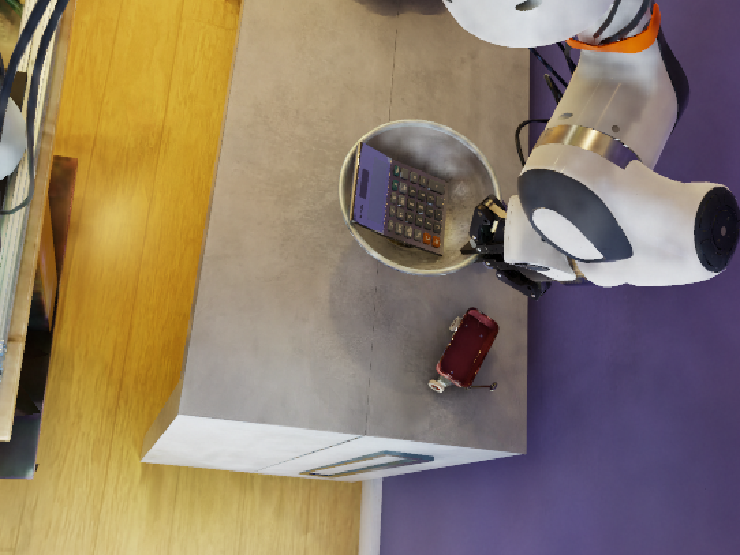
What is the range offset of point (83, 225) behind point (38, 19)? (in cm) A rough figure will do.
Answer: 130 cm
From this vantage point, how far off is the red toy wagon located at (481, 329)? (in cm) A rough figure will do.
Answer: 101 cm
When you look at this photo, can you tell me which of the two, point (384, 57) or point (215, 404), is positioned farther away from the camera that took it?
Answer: point (384, 57)
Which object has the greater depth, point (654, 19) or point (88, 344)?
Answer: point (88, 344)
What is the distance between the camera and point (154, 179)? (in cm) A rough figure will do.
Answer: 174 cm
